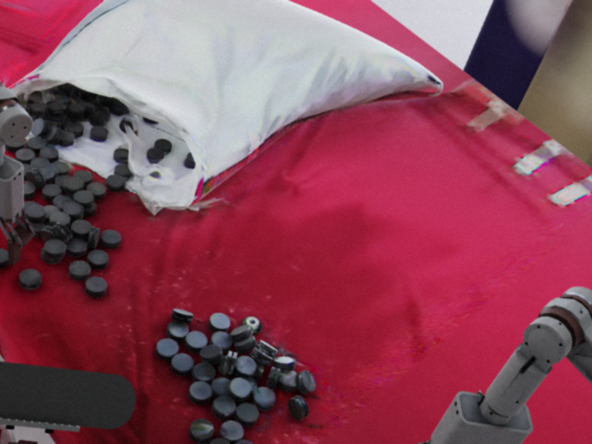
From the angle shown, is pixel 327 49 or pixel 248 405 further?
pixel 327 49

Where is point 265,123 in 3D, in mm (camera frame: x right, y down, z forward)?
(-58, -186, 1704)

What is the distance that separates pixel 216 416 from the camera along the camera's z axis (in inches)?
50.18

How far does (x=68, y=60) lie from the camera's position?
65.10 inches

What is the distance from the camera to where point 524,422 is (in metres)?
0.999

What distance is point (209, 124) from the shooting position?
5.238 ft

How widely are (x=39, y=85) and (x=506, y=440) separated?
1.048 meters

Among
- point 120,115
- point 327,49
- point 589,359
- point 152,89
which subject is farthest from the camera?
point 327,49

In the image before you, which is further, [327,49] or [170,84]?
[327,49]

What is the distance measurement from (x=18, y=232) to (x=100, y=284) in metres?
0.151

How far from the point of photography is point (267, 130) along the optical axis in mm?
1707

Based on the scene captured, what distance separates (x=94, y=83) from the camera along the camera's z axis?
1572 millimetres

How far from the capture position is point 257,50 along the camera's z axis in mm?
1777

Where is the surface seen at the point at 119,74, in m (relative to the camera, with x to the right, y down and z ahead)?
(-0.320, -0.268, 1.631)

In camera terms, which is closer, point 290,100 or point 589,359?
point 589,359

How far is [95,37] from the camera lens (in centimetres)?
172.3

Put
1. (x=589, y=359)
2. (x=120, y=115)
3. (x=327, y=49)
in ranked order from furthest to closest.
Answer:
(x=327, y=49), (x=120, y=115), (x=589, y=359)

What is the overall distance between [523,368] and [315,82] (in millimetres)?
988

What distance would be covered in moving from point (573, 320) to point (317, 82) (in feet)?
3.292

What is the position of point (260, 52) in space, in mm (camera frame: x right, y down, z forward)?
(-69, -334, 1777)

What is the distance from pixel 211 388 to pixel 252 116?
1.919 ft

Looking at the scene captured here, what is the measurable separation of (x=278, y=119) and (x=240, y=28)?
218 mm

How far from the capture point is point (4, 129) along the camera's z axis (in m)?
1.095
